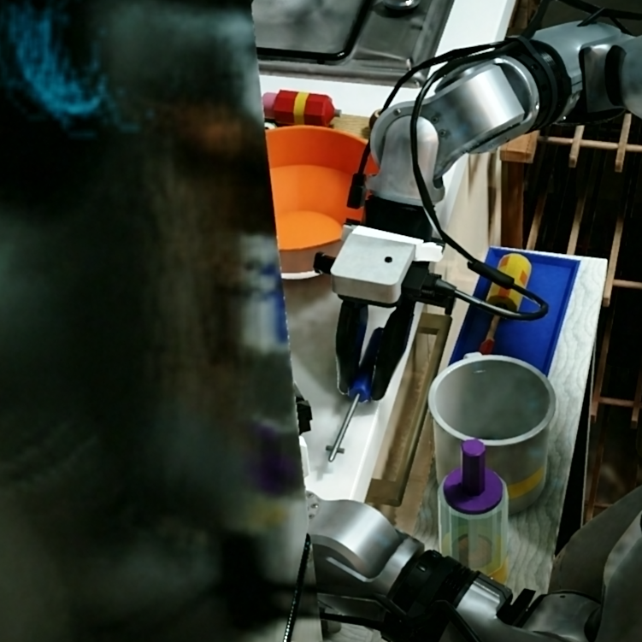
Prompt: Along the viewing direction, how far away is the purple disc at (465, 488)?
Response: 1.044 m

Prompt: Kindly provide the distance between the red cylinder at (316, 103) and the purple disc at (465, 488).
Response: 0.431 m

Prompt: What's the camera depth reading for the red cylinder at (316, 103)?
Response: 1.340 m

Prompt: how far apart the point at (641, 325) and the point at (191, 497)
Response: 1.556 m

